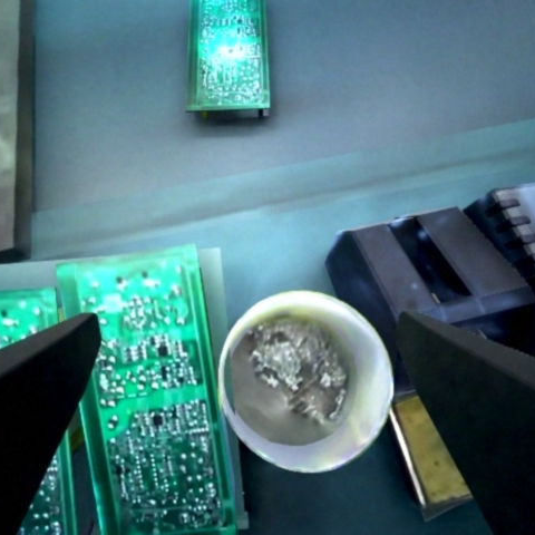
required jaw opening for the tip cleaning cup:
10.5 cm.
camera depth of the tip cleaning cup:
27.1 cm.
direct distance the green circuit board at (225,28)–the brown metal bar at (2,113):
24.5 cm.
